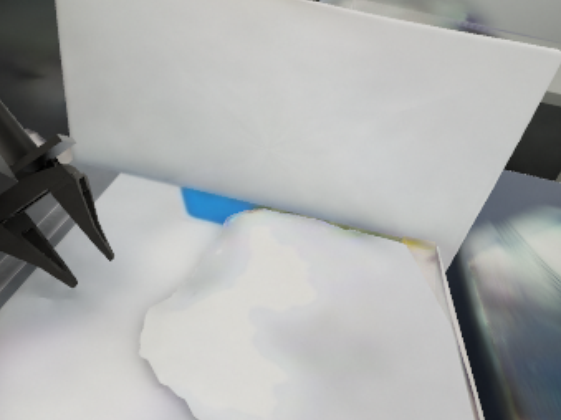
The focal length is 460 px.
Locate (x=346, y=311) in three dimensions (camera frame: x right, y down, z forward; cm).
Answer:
(6.7, 10.8, 47.4)

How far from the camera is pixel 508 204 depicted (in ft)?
2.842

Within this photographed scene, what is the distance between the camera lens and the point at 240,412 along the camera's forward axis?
35.1 cm

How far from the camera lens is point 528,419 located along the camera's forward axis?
475 millimetres

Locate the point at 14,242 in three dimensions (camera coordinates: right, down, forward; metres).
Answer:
(-0.200, 0.025, 0.328)

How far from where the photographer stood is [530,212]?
852 millimetres

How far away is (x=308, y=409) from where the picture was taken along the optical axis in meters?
0.367

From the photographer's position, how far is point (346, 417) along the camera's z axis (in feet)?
1.206

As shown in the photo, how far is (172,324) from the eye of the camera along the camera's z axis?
410 mm

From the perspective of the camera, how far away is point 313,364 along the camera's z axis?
40.7 cm

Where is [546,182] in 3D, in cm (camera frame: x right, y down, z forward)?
(54.3, -5.0, 98.0)

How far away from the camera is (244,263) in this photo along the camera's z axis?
1.659 feet
